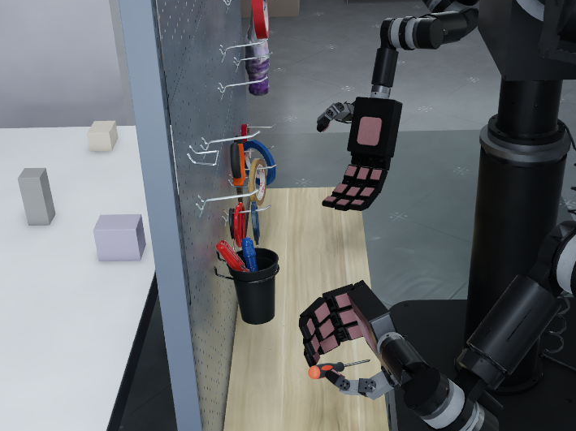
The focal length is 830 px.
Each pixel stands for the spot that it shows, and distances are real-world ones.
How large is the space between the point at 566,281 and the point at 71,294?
977 millimetres

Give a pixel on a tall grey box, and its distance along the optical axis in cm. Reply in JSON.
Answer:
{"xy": [45, 211], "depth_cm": 189.8}

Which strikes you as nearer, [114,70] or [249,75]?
[249,75]

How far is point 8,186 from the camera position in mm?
2096

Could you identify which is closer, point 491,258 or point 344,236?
point 491,258

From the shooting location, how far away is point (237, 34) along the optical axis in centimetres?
204.7

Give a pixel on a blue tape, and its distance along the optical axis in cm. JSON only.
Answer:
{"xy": [266, 154], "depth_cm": 193.5}

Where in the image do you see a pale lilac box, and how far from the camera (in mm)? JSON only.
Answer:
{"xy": [123, 235], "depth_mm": 1741}

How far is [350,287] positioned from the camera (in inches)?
57.08

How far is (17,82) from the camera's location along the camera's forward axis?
101.78 inches

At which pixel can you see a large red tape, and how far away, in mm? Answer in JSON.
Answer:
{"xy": [258, 9], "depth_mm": 1700}

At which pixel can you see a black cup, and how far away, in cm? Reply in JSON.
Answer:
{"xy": [256, 299], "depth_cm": 147.1}

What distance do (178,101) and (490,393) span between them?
1121 mm

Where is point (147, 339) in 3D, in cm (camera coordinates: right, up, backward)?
(-46.4, -41.0, -274.5)

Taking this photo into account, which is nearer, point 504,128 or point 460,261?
point 504,128

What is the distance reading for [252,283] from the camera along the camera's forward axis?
4.769 feet

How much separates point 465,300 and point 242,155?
793 millimetres

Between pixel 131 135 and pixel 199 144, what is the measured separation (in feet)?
3.53

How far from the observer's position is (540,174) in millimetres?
1600

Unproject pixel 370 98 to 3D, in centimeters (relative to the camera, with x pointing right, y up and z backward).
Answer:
(19.2, 27.4, -194.1)

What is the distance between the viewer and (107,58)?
2.53 meters

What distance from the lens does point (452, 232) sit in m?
3.24
